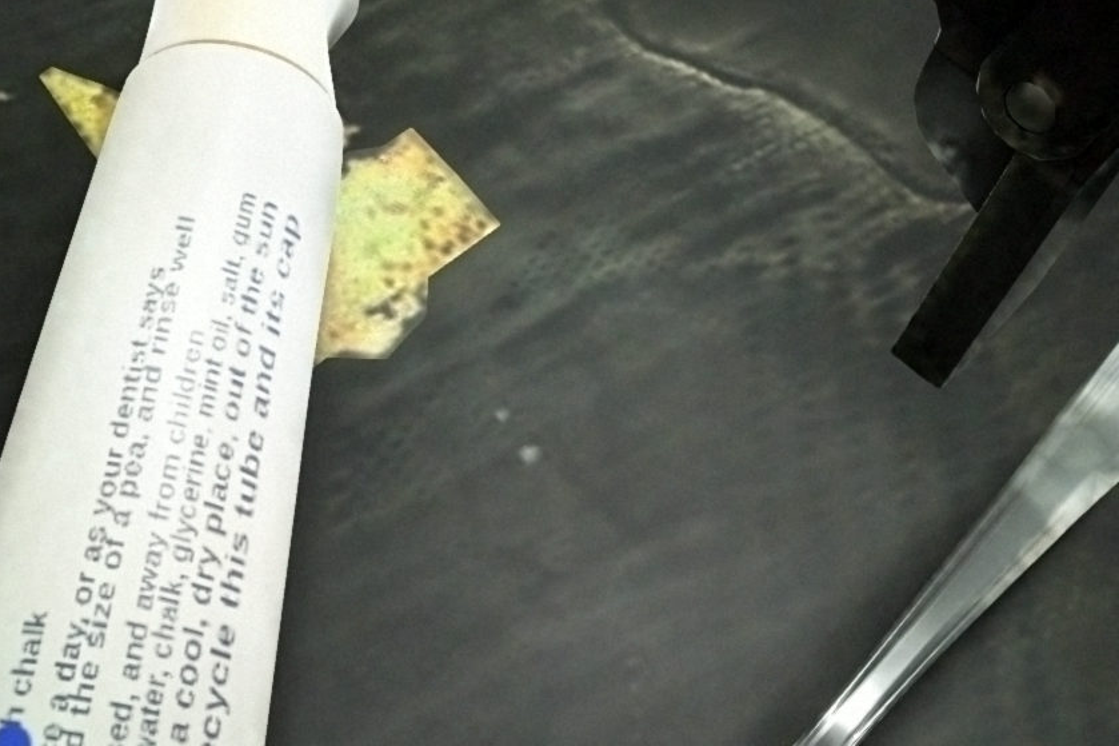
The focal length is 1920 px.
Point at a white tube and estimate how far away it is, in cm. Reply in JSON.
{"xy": [219, 279], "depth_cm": 25.6}
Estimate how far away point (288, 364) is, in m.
0.260
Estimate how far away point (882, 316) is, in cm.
30.7
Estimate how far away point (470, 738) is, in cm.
25.9
